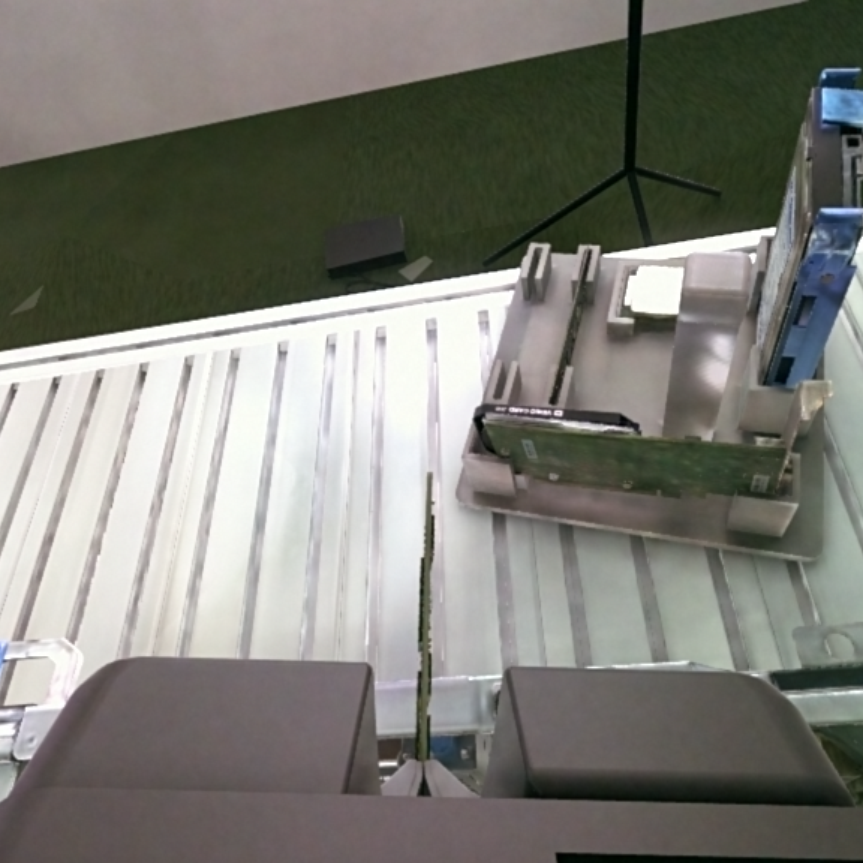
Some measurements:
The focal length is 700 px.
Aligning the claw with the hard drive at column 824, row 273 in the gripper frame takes 18cm right and 6cm up.
